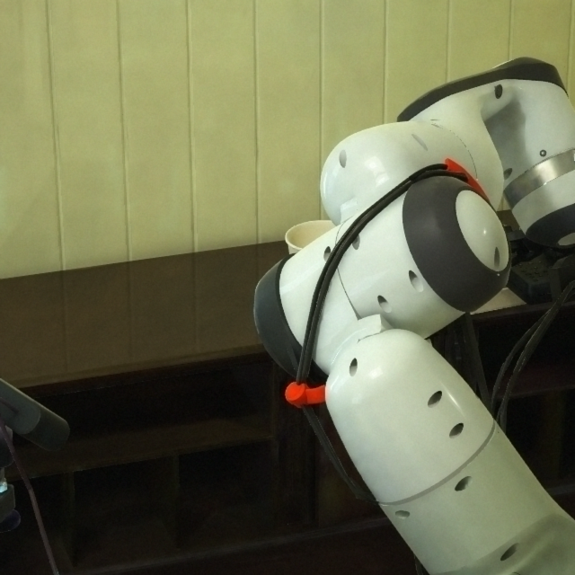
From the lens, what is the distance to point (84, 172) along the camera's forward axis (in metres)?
2.43

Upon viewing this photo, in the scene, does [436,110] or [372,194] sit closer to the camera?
[372,194]

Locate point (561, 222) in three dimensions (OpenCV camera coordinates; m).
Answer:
(0.256, -0.061, 1.903)

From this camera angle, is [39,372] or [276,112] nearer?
[39,372]

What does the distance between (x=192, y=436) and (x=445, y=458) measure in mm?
841

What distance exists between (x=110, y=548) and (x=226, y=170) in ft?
1.59

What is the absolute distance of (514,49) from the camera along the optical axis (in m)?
2.56

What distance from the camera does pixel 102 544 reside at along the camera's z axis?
92.74 inches

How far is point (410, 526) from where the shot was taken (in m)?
1.54

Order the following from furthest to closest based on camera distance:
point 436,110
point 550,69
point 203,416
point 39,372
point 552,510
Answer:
point 203,416 > point 39,372 > point 550,69 > point 436,110 > point 552,510

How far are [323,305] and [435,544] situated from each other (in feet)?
0.66

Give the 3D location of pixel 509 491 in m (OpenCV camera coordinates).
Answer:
(0.167, 0.154, 1.536)

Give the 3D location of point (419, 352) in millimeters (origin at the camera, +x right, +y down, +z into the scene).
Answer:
(98, 49, 1525)

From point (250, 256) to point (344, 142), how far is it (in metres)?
0.84

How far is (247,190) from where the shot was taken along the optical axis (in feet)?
8.25

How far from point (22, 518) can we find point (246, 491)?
27.0 cm

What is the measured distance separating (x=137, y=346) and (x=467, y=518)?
80.4 cm

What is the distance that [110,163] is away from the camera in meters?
2.44

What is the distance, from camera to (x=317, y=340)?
5.201 ft

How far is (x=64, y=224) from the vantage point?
245.1cm

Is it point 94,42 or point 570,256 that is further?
point 94,42

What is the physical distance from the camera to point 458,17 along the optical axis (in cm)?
251.3

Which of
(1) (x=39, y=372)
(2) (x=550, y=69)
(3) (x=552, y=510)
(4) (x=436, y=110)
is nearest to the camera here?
(3) (x=552, y=510)
